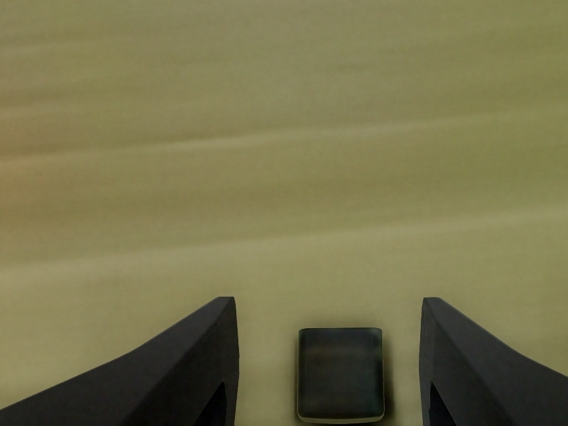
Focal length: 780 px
With the gripper as reference, the surface at <134, 62> sits to the left.
In the gripper's camera frame, the direction toward the surface at <134, 62> is up.
The distance from the fingertips to the surface at <463, 211> is 5.8 centimetres.
The fingertips will meet the surface at <447, 110> after a gripper-frame move of 2.7 centimetres right, 1.3 centimetres up and 7.0 centimetres forward.
The fingertips would draw level with the surface at <134, 62> after a forward move of 8.2 centimetres.
